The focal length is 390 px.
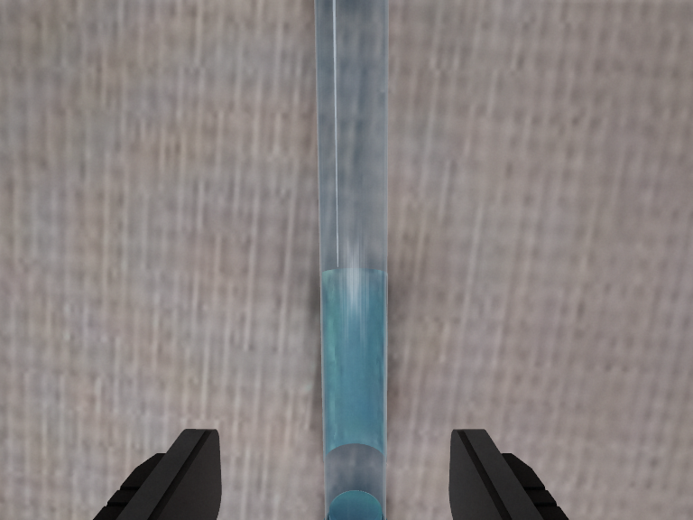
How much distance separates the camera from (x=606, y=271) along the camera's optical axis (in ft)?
0.58

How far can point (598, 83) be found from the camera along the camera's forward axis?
0.17 m

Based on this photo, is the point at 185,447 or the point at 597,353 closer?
the point at 185,447

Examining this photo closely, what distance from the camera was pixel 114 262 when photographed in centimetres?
17.6

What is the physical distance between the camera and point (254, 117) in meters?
0.17

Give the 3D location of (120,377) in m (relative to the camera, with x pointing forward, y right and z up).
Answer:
(0.183, -0.106, -0.055)

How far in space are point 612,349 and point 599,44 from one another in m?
0.13

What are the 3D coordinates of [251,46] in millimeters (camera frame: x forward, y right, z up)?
(163, -40, 89)

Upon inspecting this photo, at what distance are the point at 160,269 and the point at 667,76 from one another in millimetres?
234

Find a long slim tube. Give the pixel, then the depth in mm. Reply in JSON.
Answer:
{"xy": [359, 77], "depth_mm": 136}

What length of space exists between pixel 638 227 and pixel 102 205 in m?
0.24

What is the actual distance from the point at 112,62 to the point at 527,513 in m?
0.20

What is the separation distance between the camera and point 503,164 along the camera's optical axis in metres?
0.17

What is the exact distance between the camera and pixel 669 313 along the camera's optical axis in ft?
0.59

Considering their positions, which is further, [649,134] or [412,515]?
[412,515]

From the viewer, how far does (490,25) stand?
16.2cm

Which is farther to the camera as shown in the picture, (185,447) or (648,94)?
(648,94)

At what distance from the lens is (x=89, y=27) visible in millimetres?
162
